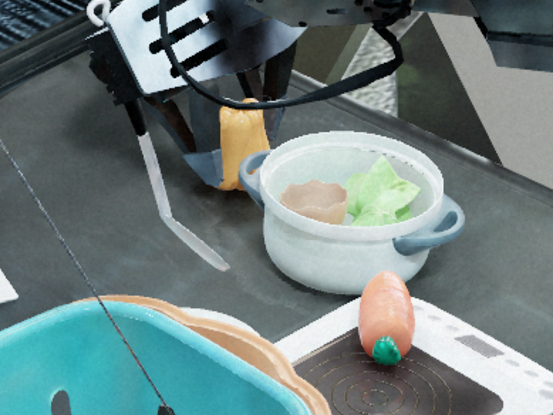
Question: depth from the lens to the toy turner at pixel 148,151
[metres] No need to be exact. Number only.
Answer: 1.5

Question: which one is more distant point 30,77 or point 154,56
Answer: point 30,77

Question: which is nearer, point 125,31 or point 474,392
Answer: point 125,31

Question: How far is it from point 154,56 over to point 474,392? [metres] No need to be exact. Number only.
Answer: 0.4

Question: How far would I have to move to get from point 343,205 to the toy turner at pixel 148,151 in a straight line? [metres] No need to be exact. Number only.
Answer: 0.4

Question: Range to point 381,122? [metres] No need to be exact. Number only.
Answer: 2.0

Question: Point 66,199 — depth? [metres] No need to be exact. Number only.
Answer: 1.9

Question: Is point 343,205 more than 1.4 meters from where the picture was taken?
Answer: yes

